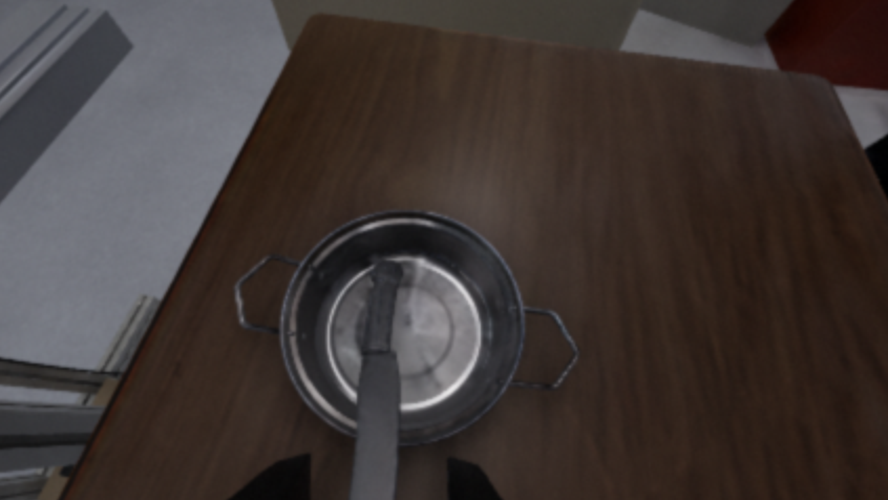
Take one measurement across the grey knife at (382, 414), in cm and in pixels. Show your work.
Physical size ≈ 1.6 cm
Opposite edges: (357, 412), (400, 416)
Size in pixels = sqrt((400 - 357)^2 + (416 - 412)^2) = 43 px
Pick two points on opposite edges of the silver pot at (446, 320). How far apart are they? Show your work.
Physical size ≈ 10.1 cm
Opposite edges: (357, 218), (454, 434)
Size in pixels = sqrt((454 - 357)^2 + (434 - 218)^2) = 237 px
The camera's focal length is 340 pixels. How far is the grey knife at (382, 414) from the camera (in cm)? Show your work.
Depth = focal length * physical size / size in pixels = 340 * 1.6 / 43 = 12.7 cm
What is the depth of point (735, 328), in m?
0.169
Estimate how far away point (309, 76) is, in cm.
24.3
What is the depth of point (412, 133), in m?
0.222
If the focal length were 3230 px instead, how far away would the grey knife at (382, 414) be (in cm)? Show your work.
Depth = focal length * physical size / size in pixels = 3230 * 1.6 / 43 = 120.2 cm
